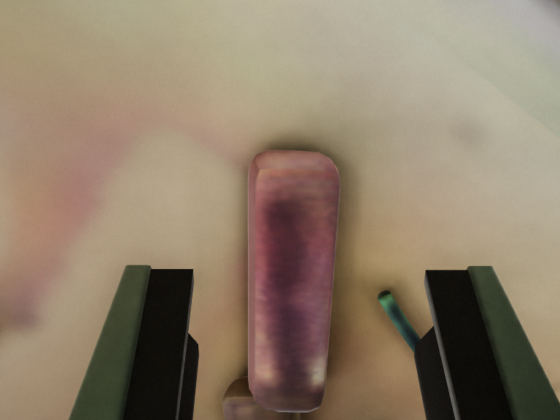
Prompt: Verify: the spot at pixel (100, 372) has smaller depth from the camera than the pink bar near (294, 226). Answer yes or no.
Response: yes

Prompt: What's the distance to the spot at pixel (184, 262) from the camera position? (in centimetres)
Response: Roughly 18.8 cm from the viewpoint.

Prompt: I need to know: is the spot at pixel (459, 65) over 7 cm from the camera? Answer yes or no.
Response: yes

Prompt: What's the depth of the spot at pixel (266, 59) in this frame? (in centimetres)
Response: It's 15.9 cm away.

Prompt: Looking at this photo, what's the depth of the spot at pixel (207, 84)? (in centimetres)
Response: 16.2 cm, roughly.

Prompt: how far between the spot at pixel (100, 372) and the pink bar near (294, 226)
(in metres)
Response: Close to 0.057 m.

